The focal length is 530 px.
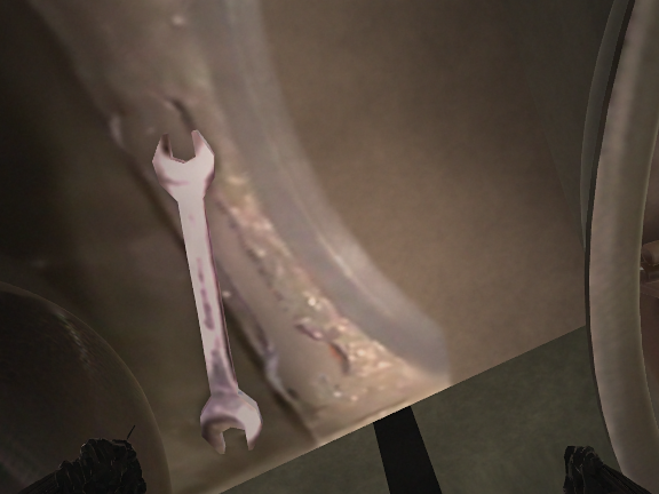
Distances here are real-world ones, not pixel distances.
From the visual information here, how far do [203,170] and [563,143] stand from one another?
160 millimetres

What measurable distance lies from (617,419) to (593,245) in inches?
1.85

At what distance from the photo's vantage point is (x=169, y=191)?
0.237m

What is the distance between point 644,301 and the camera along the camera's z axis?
0.690 ft

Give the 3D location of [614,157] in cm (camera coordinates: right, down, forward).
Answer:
(5.5, -1.7, 10.1)

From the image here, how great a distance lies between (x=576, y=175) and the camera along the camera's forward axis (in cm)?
23.8

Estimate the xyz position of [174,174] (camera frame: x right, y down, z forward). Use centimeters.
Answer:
(-6.7, -3.2, 23.5)

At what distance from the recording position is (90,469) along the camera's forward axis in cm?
8.0

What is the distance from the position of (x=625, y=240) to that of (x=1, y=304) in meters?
0.190

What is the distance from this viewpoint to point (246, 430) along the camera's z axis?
0.284 m

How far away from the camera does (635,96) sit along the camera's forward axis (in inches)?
3.81

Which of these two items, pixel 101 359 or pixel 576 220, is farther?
pixel 576 220

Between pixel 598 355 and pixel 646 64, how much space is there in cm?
6.1

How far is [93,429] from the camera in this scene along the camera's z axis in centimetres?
16.4

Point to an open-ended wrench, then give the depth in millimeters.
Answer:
[246,417], 281 millimeters

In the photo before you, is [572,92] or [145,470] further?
[572,92]

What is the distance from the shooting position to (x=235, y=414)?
0.919ft

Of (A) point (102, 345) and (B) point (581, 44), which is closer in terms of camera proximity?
(B) point (581, 44)
